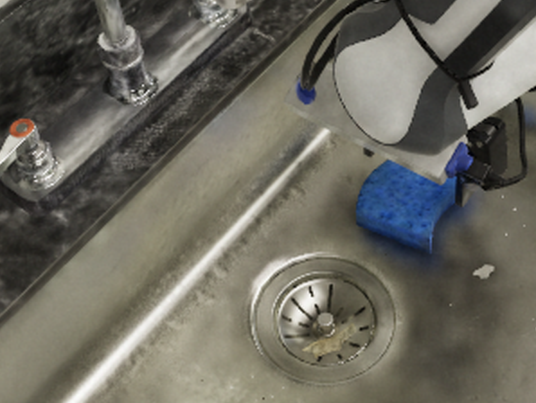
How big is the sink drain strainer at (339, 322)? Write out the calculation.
Physical span ~ 8.0 cm
Endpoints: (277, 322), (374, 322)
Span in pixels = 374 - 277 = 97 px
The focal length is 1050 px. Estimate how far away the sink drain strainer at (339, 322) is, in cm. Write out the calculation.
Depth = focal length * physical span / span in pixels = 1050 * 8.0 / 97 = 86.6 cm
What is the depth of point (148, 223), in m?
0.84
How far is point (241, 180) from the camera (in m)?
0.92
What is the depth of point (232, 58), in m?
0.88
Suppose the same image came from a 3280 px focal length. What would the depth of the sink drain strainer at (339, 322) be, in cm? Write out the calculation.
Depth = focal length * physical span / span in pixels = 3280 * 8.0 / 97 = 270.5 cm
